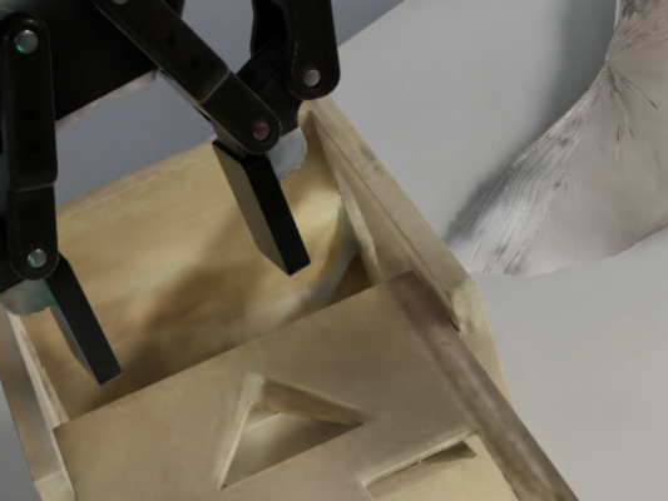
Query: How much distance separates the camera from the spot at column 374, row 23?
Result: 99.8 centimeters
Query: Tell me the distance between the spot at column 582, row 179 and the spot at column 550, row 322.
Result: 8.2 centimeters
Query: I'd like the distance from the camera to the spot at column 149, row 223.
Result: 66.5 centimeters
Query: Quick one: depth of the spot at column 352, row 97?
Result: 94.4 centimeters
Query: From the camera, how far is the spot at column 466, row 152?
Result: 87.5 centimeters
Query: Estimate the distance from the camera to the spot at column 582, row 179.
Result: 81.3 centimeters
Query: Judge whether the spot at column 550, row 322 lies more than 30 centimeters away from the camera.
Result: Yes
